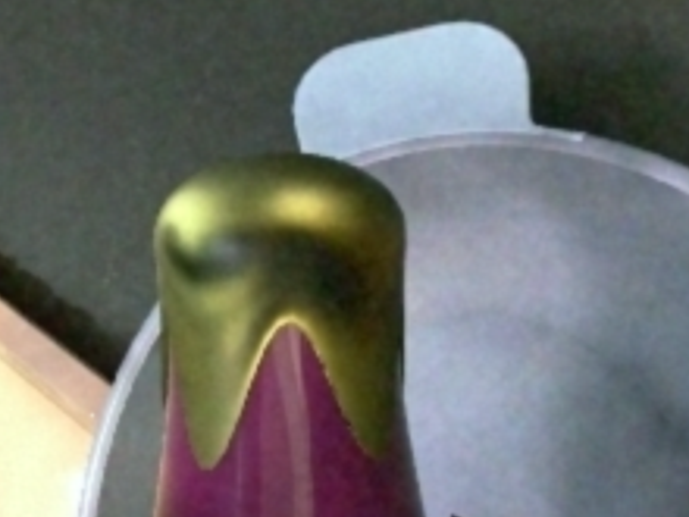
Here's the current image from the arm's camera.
The picture puts the toy eggplant at pixel (286, 302) at a depth of 2 inches.
In this photo, of the spot at (223, 493) and the spot at (621, 239), the one closer to the camera is the spot at (223, 493).
The spot at (255, 249) lies at roughly 2 inches from the camera.
In camera coordinates, the spot at (48, 89) has a depth of 8 inches.
